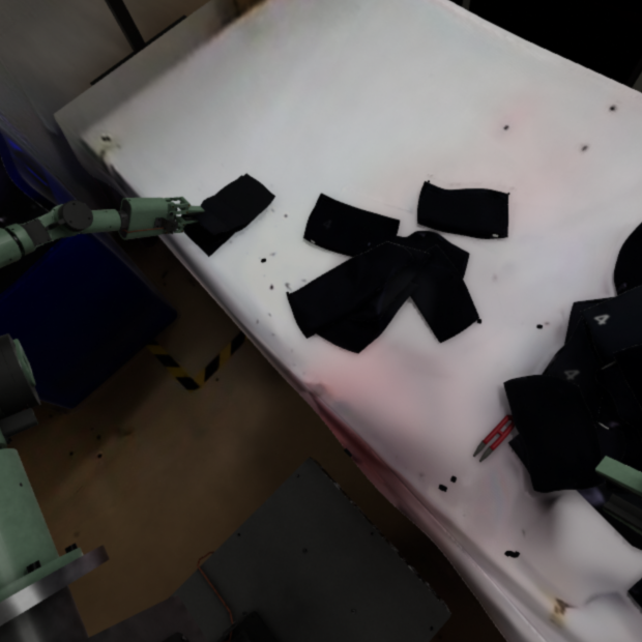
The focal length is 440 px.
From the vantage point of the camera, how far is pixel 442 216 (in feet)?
3.628

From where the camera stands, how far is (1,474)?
401 millimetres

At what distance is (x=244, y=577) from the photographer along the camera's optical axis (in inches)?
46.70

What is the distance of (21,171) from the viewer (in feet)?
4.589

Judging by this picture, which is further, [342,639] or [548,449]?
[342,639]

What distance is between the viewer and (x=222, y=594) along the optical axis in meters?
1.178

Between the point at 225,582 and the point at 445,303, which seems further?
the point at 225,582

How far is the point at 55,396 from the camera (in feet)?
5.522

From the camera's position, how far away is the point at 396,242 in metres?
1.098

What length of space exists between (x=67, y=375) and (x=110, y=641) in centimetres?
149.1

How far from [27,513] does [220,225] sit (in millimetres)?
842

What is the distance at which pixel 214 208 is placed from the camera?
1.172m

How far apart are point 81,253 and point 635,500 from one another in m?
1.490

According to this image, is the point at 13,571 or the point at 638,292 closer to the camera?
the point at 13,571

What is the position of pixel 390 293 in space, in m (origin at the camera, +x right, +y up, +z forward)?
(0.164, 0.065, 1.032)

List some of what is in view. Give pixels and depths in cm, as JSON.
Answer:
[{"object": "black cloth", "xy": [536, 409], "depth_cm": 87.5}, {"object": "dark cloth", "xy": [228, 206], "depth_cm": 118.7}]

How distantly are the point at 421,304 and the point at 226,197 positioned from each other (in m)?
0.604

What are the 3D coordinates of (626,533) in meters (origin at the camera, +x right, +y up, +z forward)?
(0.566, -0.393, 0.811)
